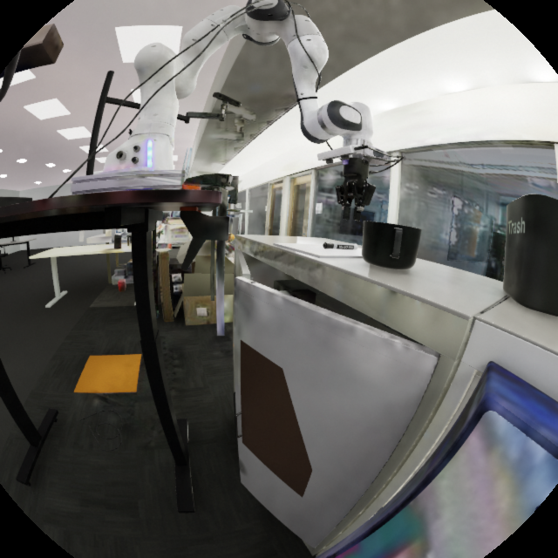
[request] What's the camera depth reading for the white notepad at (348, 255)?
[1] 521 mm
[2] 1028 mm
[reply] 1
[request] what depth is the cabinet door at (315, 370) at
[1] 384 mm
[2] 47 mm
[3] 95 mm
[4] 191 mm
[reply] 1
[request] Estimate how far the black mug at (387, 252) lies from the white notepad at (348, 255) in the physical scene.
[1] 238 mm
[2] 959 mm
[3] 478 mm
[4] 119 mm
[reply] 4
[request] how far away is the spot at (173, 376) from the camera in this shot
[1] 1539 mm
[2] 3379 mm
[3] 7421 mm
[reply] 1
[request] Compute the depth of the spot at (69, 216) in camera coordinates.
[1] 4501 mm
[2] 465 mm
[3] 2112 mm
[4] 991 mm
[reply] 2
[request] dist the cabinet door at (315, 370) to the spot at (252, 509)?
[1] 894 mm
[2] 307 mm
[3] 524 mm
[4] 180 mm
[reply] 1
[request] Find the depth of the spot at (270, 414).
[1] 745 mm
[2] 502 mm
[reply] 2
